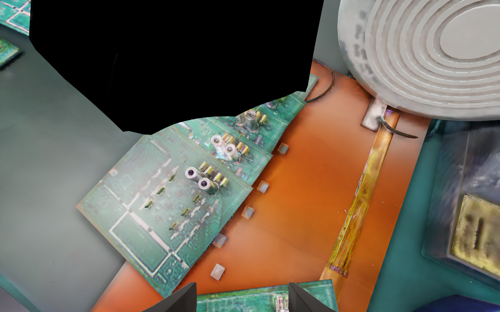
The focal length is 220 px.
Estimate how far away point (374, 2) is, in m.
0.169
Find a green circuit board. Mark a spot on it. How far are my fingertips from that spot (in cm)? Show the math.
Where the fingertips would meet: at (242, 294), depth ~ 10.6 cm
Green circuit board: at (130, 216), depth ~ 20.8 cm
Forward = object depth - fingertip depth = 20.8 - 10.6 = 10.2 cm
Right of the fingertips ~ -11.1 cm
Down from the fingertips ~ -1.1 cm
Distance = sqrt(forward**2 + right**2 + down**2) = sqrt(10.2**2 + (-11.1)**2 + (-1.1)**2) = 15.1 cm
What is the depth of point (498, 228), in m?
0.194
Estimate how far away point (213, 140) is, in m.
0.197
